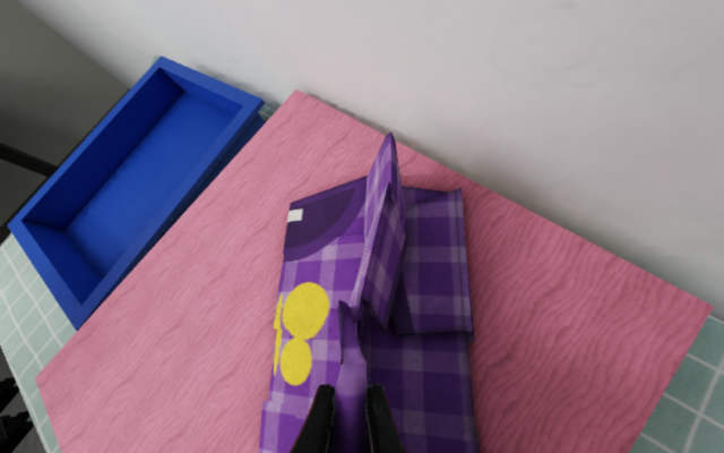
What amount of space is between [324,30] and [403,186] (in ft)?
0.494

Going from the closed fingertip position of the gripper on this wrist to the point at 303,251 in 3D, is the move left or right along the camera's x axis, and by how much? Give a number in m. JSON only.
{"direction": "left", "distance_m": 0.050}

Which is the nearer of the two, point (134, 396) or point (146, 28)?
point (134, 396)

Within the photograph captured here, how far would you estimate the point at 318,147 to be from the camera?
306 mm

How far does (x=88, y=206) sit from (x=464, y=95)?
25.62 inches

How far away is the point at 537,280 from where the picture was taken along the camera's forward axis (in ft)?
0.687

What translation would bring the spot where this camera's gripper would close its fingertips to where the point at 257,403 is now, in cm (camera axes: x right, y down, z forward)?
(-8.4, 7.9, 12.2)

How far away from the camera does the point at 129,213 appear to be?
0.469 meters

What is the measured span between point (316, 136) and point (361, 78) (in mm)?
82

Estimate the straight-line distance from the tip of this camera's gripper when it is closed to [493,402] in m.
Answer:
0.137

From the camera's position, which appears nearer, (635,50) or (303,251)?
(635,50)

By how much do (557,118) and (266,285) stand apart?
0.267 m

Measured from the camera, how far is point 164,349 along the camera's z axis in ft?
0.882

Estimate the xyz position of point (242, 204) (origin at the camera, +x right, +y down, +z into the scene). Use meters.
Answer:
(-0.133, -0.025, 0.306)

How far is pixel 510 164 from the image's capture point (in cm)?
24.0

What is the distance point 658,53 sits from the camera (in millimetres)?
120

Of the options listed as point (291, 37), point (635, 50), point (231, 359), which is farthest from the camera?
point (291, 37)

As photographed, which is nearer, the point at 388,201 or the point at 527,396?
the point at 388,201

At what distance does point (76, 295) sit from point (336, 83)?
43.4 centimetres

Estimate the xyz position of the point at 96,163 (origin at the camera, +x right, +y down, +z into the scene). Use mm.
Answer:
(-473, -112, 488)

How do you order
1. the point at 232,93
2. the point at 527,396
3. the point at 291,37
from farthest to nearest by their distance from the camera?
the point at 232,93, the point at 291,37, the point at 527,396

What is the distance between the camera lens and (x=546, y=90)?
164 millimetres

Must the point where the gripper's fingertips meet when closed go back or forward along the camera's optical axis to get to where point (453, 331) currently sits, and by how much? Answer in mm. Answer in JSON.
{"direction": "forward", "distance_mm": 96}

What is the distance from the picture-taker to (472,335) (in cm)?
20.5

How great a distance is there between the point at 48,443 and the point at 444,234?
1.899 ft

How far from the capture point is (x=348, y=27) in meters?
0.216

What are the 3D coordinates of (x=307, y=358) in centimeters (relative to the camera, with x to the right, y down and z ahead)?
(-4.3, 10.3, 21.4)
